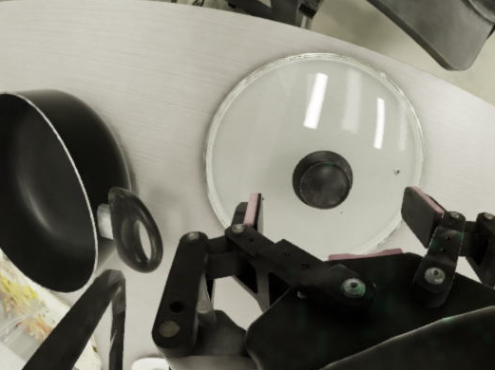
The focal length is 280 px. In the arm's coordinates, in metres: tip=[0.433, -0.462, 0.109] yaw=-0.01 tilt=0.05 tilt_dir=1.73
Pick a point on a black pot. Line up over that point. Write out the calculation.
Black pot: pixel (24, 150)
Spot straight below the gripper: (314, 158)
Error right in the picture: about -0.410 m
Error up in the picture: about 0.016 m
Picture right, in the arm's axes = (cos(yaw), sin(yaw)) = (cos(-0.01), sin(-0.01)) = (1.000, -0.010)
Picture up, in the arm's axes = (-sin(yaw), cos(yaw)) = (0.010, 1.000)
Move = error right * picture right + error up * picture up = -0.410 * (1.000, -0.010) + 0.016 * (0.010, 1.000) = (-0.410, 0.020) m
Goal = tip + move = (0.433, -0.462) + (-0.410, 0.020) = (0.023, -0.442) m
Length of the move = sqrt((-0.410)^2 + 0.020^2) = 0.410 m
Already lined up (within 0.02 m)? 0.410 >= 0.02, so no
